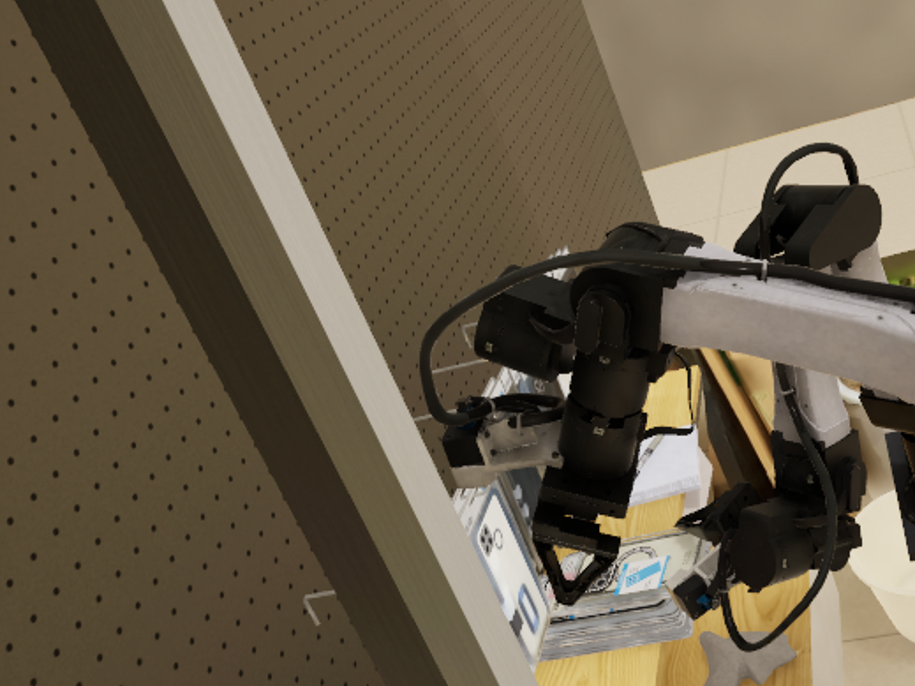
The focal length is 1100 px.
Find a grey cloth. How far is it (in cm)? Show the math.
Pixel: (721, 669)
Edge pixels: (708, 669), (787, 661)
Apparent size = sqrt((787 - 708)^2 + (669 - 661)^2) = 79 px
Actual size: about 10.6 cm
Depth = focal length * actual size / apparent size = 1100 * 10.6 / 79 = 147.6 cm
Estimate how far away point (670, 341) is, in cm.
72.1
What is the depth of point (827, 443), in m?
1.059
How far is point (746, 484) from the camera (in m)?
1.169
